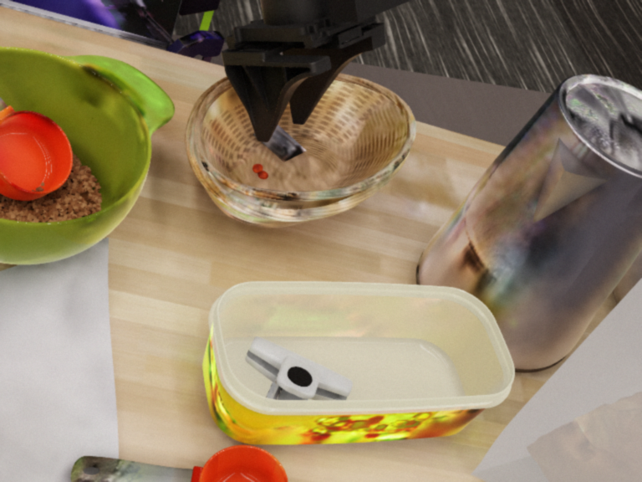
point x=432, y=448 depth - 74cm
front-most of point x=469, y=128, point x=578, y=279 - point x=578, y=279
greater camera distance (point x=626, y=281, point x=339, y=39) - point x=626, y=281
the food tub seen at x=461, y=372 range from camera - 79cm
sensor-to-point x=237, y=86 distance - 80cm
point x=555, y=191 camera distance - 70cm
